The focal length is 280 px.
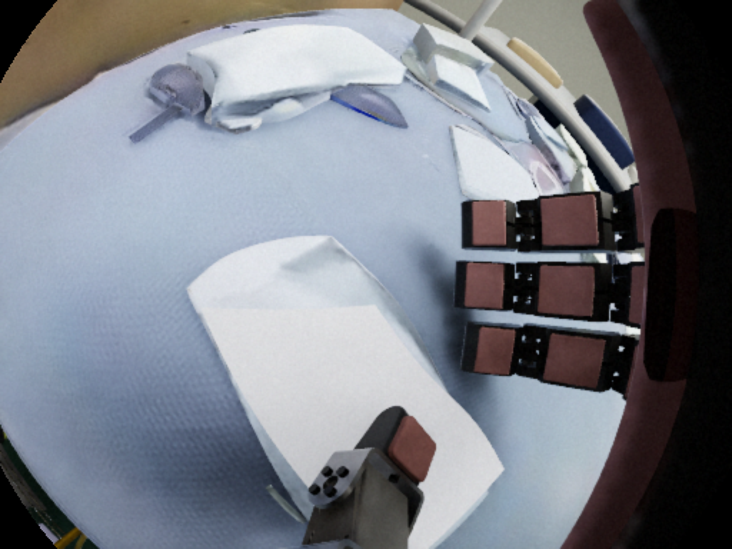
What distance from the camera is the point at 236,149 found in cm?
14.6

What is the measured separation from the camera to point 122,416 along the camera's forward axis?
7.8cm

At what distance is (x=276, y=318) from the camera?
0.118 m

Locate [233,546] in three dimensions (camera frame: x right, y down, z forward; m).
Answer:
(-0.058, 0.119, 0.073)

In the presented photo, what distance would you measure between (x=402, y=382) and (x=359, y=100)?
0.202 metres

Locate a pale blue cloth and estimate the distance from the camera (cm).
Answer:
(505, 123), 30.5 cm

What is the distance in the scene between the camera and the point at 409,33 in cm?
34.2

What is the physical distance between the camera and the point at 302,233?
142 millimetres

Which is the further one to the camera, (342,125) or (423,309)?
(342,125)

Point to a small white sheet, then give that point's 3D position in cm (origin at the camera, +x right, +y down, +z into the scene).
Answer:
[491, 165], at (11.7, -10.2, 23.4)

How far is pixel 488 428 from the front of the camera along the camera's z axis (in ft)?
0.460

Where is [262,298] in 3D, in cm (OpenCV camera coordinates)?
(-4.6, 1.0, 12.0)

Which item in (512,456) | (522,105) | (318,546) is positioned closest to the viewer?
(318,546)

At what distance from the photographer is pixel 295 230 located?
0.141 metres

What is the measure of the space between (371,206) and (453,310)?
79 mm

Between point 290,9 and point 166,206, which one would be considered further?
point 290,9

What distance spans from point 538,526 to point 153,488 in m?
0.244

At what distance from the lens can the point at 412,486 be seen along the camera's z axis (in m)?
0.083
